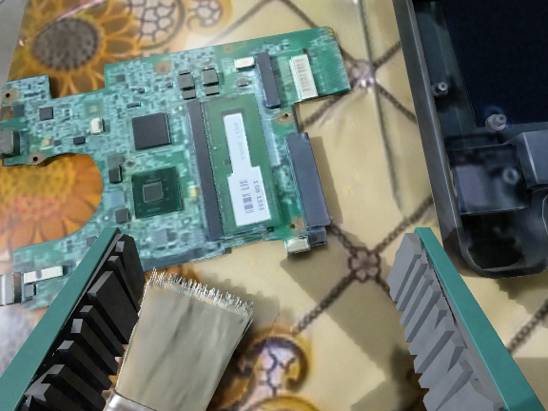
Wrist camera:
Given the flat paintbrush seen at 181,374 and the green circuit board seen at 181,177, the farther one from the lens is the green circuit board.
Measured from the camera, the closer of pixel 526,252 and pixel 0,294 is pixel 526,252.
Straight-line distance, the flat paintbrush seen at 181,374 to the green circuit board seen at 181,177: 8.7 centimeters.
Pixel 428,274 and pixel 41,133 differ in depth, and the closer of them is pixel 428,274.
